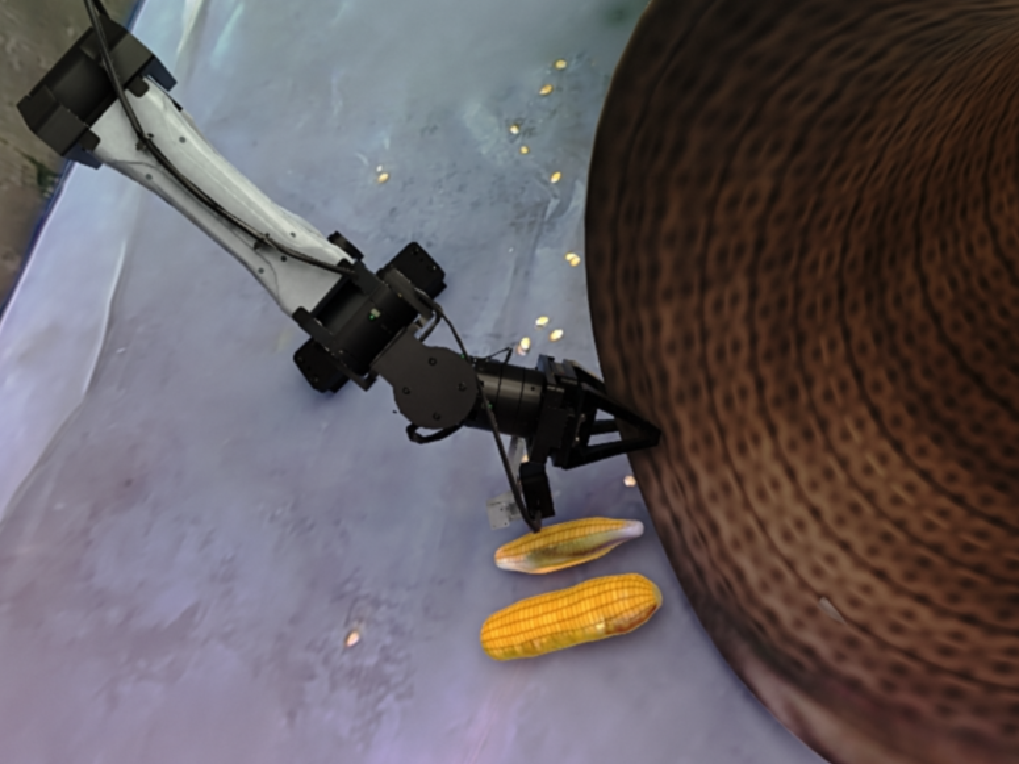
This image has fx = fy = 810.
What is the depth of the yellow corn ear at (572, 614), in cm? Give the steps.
True size ~ 16.5 cm
Opposite edges: (480, 638), (660, 593)
Apparent size = sqrt((660 - 480)**2 + (638 - 593)**2) = 186 px
Depth = focal length * true size / apparent size = 810 * 16.5 / 186 = 71.9 cm
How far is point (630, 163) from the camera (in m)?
0.495
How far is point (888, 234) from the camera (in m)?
0.626
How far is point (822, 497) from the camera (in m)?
0.643
